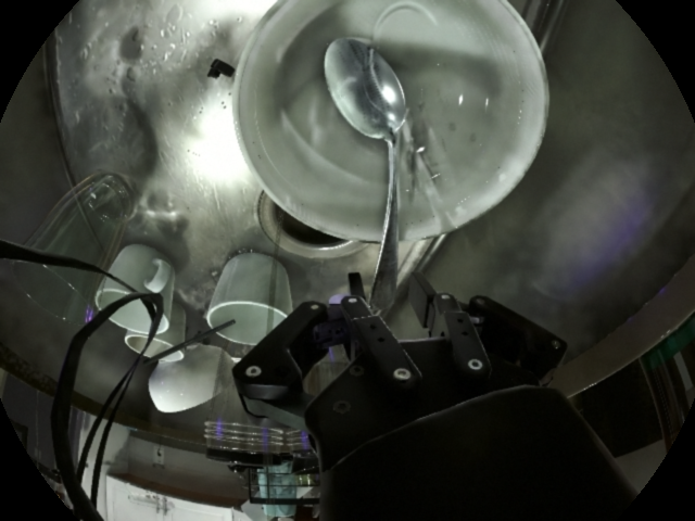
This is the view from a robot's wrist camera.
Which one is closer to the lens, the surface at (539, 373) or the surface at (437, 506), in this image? surface at (437, 506)
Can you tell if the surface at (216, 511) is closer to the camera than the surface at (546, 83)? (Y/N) N.
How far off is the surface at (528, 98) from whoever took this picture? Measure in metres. 0.099
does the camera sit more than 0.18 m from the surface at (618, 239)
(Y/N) N.
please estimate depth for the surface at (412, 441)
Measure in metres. 0.036
